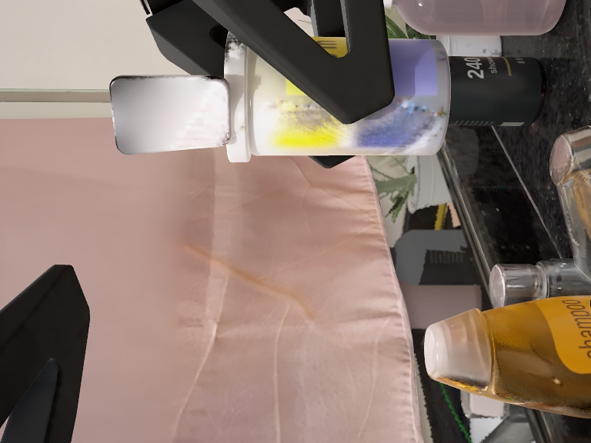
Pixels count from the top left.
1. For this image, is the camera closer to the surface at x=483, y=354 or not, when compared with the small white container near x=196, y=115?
no
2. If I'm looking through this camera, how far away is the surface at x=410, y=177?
The camera is 60.1 centimeters from the surface at x=410, y=177.
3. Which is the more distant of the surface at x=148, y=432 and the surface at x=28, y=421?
The more distant is the surface at x=148, y=432.
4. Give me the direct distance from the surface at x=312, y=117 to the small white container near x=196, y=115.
Just about 2.9 centimeters.
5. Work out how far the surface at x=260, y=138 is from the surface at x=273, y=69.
~1.8 centimeters
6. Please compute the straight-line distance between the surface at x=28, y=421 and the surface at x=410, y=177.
53.7 centimeters or so.
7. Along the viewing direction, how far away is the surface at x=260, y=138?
15.7 centimeters from the camera.
